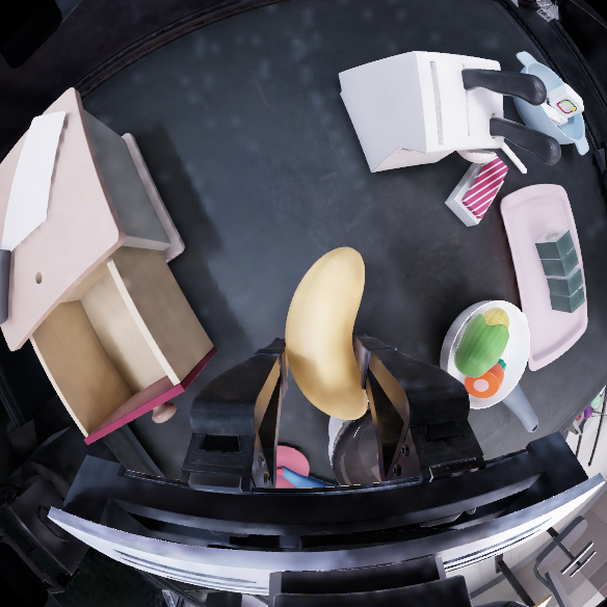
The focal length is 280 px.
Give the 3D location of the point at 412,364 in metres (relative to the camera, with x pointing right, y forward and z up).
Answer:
(0.039, 0.096, -0.022)

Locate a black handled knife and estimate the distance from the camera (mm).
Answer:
(533, 140), 103 mm

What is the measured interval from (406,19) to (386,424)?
448 millimetres

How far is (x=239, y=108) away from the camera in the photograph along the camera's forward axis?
228 millimetres

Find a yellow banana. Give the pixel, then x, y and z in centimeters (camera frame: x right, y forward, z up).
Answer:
[324,286], at (1.0, 12.8, 0.8)

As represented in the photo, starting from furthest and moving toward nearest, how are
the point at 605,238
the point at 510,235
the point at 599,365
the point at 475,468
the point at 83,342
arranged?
the point at 599,365 → the point at 605,238 → the point at 510,235 → the point at 83,342 → the point at 475,468

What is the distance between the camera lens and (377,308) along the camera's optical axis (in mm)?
256

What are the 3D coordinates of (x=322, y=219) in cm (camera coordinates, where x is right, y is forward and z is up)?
(1.7, 24.5, 7.5)

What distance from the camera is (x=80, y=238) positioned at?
5.19 inches

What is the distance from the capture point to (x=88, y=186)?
12.9 centimetres

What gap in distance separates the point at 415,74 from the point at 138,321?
0.218 meters

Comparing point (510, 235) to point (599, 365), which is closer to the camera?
point (510, 235)

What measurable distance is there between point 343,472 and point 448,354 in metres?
0.138

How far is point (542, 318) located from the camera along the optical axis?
0.265m

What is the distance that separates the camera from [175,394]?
15.4 centimetres

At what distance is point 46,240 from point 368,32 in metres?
0.382

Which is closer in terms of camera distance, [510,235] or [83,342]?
[83,342]

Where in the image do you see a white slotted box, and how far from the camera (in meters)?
(428, 101), 0.123 meters

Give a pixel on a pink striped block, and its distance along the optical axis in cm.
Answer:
(477, 203), 22.0 cm

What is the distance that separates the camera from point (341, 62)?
0.226 metres

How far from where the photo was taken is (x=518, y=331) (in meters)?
0.249
